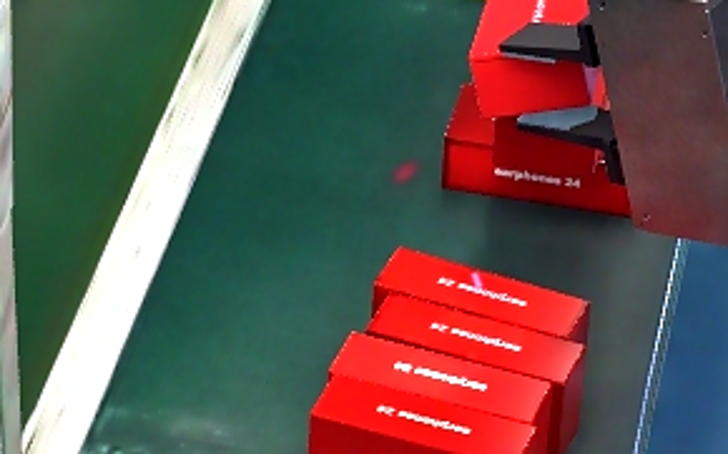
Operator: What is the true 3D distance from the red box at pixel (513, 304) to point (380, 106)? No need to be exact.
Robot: 0.3m
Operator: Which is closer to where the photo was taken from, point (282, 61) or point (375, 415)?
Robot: point (375, 415)
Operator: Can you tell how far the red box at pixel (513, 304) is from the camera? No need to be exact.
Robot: 2.2m
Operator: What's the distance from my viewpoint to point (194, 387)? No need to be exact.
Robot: 2.3m
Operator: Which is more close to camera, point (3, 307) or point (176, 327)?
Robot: point (3, 307)
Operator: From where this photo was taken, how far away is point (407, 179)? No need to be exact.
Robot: 2.5m
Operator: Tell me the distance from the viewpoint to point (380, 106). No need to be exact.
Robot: 2.5m
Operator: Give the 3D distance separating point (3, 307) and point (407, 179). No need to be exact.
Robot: 0.5m
